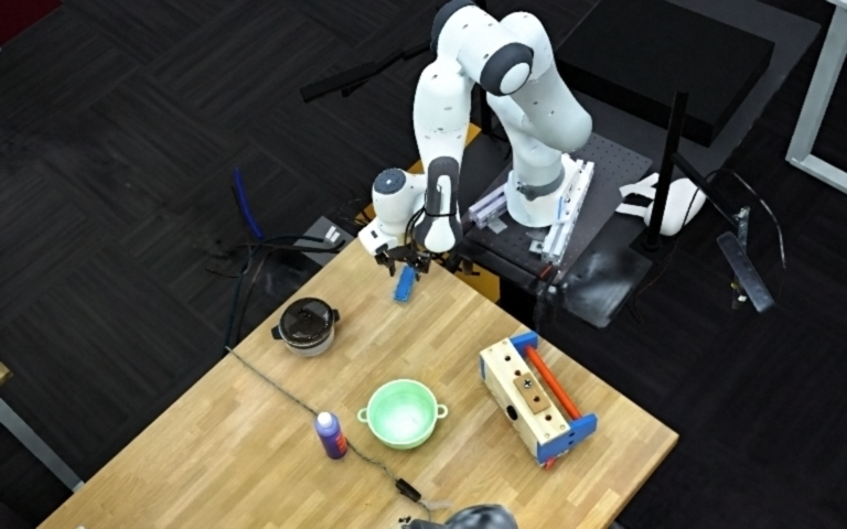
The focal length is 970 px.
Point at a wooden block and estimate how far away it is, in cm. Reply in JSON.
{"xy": [532, 396], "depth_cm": 202.0}
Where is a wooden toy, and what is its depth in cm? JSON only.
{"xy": [495, 362], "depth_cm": 208.4}
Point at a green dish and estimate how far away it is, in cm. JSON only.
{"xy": [409, 427], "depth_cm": 214.4}
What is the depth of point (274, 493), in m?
2.087
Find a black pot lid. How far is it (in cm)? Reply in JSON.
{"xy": [310, 322], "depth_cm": 223.0}
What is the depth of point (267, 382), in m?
2.239
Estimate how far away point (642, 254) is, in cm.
234.2
